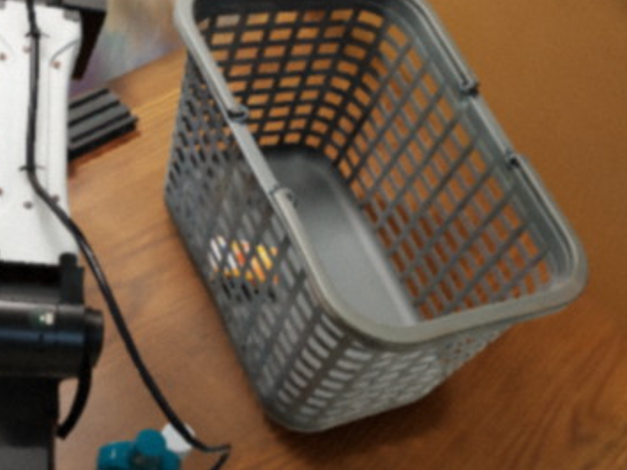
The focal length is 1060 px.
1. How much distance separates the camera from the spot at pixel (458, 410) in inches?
Roughly 47.5 inches
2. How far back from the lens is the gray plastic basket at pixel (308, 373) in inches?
Roughly 44.6 inches
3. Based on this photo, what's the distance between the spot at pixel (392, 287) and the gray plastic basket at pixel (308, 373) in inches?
Roughly 6.8 inches
